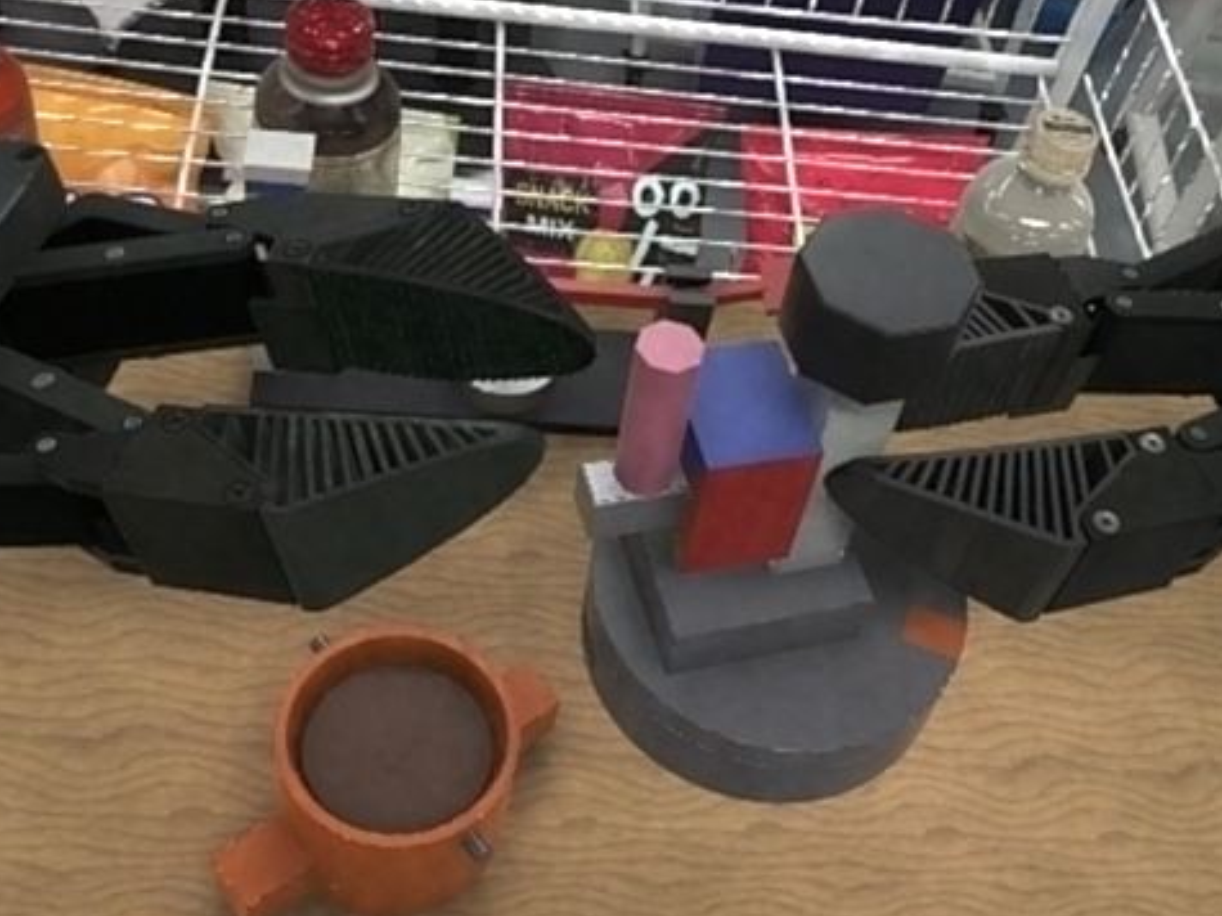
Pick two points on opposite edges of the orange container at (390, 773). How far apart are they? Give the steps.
True size ≈ 9.0 cm
Edge pixels: (332, 905), (450, 638)
Apparent size = √((450 - 332)² + (905 - 638)²) = 292 px
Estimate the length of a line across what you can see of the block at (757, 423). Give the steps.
True size ≈ 4.7 cm
Edge pixels: (733, 565), (772, 340)
Apparent size = √((772 - 733)² + (565 - 340)²) = 228 px
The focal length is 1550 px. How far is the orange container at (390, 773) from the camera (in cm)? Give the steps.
Depth = focal length · true size / apparent size = 1550 · 9.0 / 292 = 47.8 cm
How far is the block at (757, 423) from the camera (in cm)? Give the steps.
Depth = focal length · true size / apparent size = 1550 · 4.7 / 228 = 32.0 cm
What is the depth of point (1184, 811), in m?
0.56
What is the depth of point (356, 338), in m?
0.33
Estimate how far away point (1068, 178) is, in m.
0.71
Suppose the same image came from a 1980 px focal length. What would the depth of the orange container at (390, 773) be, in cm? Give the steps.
Depth = focal length · true size / apparent size = 1980 · 9.0 / 292 = 61.0 cm
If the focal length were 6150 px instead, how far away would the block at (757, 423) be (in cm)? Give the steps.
Depth = focal length · true size / apparent size = 6150 · 4.7 / 228 = 126.8 cm
